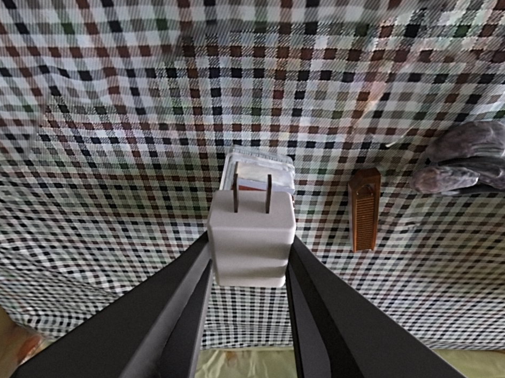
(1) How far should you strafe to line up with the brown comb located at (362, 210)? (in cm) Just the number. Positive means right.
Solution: 9.9
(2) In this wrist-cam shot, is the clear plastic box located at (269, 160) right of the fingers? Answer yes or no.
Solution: yes
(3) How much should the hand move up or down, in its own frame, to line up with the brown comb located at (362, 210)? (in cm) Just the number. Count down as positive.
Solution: 4.0
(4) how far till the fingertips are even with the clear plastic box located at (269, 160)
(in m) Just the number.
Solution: 0.064
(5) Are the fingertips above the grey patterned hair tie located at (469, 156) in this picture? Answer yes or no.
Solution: no
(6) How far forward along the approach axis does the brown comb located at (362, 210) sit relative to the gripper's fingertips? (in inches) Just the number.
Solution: 3.0
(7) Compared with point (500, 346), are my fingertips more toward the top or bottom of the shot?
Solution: top
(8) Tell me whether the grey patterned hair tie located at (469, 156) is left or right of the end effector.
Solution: right
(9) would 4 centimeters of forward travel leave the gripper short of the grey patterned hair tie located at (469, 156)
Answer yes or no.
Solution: yes
